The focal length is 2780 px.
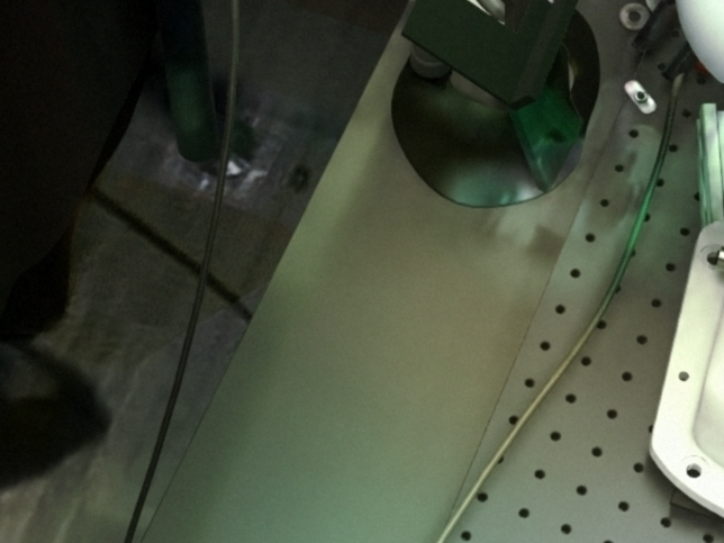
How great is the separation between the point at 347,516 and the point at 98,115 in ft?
3.496

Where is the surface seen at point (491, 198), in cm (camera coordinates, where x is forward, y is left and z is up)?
(166.1, -7.8, 4.4)

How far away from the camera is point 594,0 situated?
172.6 cm

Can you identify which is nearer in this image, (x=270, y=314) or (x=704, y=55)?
(x=704, y=55)

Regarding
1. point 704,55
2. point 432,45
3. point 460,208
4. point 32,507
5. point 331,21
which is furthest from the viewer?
point 331,21

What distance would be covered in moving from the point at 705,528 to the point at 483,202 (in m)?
0.242

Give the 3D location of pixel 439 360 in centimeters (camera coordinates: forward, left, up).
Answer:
(162.1, -4.5, -5.2)

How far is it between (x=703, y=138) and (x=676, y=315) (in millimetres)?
109

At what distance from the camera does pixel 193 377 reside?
100.01 inches

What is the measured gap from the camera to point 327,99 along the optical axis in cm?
266.4

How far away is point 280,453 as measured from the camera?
1.597 metres

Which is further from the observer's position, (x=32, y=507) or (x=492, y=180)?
(x=32, y=507)

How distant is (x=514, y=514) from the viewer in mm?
1566

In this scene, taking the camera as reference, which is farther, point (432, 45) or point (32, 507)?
point (32, 507)

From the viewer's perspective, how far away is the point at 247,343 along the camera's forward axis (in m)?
1.627

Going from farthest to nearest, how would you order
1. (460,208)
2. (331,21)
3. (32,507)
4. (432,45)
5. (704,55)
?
(331,21) > (32,507) > (460,208) > (432,45) > (704,55)

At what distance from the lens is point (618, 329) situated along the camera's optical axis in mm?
1615

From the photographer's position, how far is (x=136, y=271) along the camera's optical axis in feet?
8.487

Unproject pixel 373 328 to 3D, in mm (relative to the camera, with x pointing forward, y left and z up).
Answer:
(1630, -7, -34)

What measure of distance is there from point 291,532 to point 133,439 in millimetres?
953

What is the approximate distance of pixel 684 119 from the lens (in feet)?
5.492

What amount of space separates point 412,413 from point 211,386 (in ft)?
3.097

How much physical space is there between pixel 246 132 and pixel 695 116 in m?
1.023
